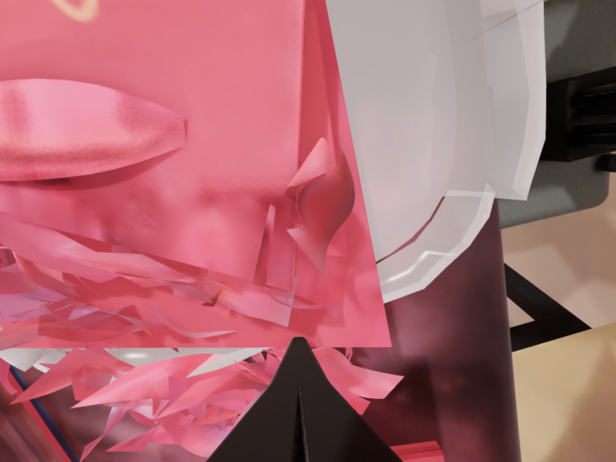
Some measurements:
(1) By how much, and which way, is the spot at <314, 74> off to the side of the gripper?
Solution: Right by 0.006m
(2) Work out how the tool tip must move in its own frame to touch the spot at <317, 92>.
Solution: Right by 0.006m; up by 0.088m; forward by 0.009m
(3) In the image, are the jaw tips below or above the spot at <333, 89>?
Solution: Below
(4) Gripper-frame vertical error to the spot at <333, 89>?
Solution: Up by 0.089m
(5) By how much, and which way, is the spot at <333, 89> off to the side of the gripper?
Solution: Right by 0.012m
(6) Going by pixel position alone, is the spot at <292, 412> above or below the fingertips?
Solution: Below
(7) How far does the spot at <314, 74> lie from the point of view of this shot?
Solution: 0.087m
